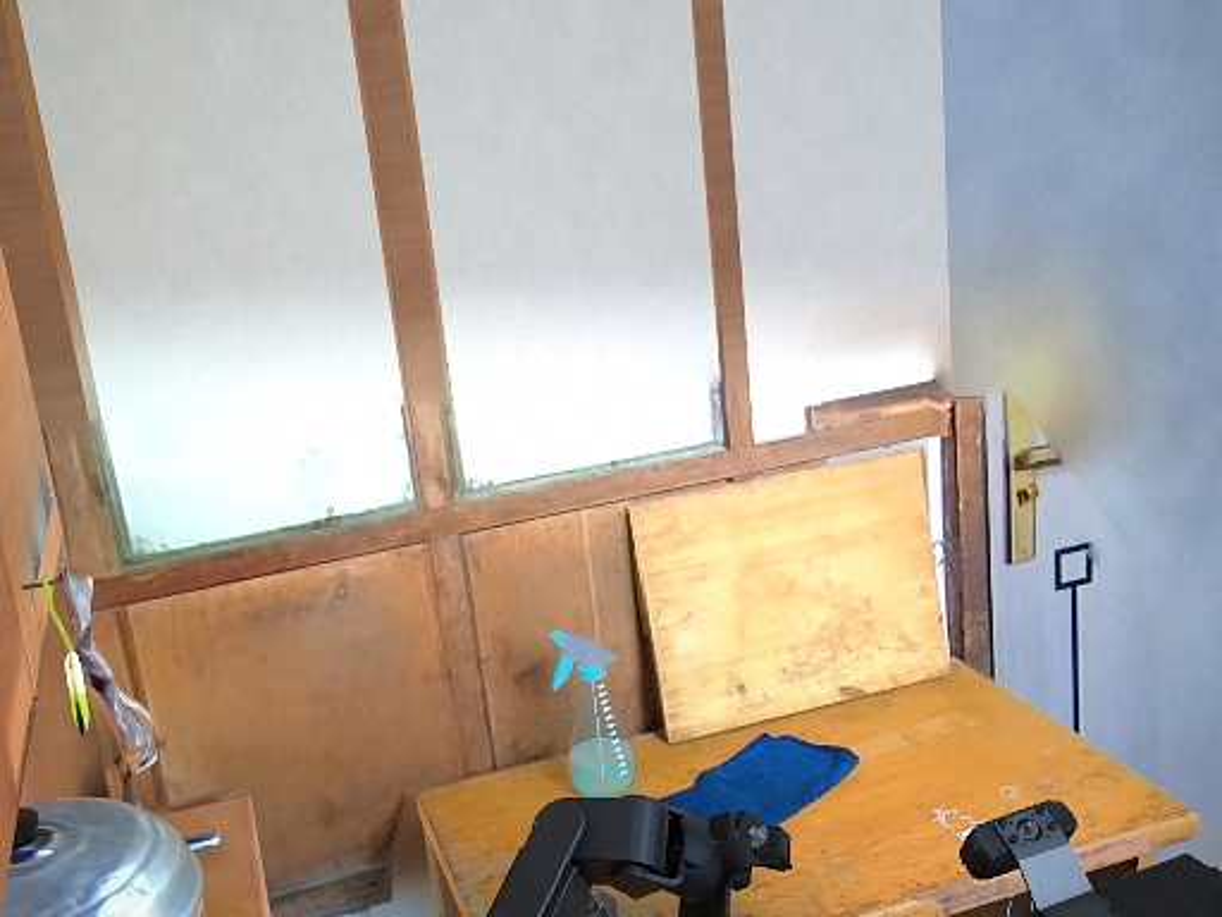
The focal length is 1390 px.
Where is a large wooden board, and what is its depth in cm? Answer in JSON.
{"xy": [772, 564], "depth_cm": 174.0}
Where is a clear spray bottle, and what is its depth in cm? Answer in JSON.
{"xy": [602, 727], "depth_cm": 158.8}
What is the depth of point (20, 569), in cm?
102.1
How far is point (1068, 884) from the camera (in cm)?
108.1
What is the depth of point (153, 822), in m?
1.324
